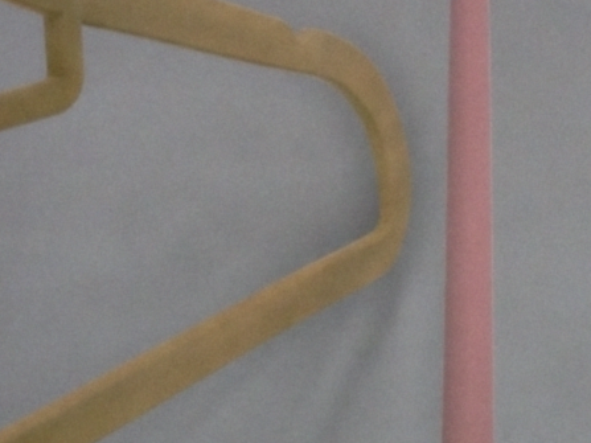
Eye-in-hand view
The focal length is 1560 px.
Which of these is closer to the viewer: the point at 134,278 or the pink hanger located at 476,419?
The pink hanger located at 476,419
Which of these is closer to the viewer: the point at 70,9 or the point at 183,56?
The point at 70,9
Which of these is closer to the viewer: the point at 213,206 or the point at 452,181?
The point at 452,181
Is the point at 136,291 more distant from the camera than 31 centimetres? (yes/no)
Yes
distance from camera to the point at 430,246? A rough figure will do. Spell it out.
Forty-five centimetres
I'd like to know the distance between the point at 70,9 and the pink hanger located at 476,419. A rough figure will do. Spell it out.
Eighteen centimetres
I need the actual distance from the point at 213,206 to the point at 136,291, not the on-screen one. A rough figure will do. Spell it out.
Three centimetres
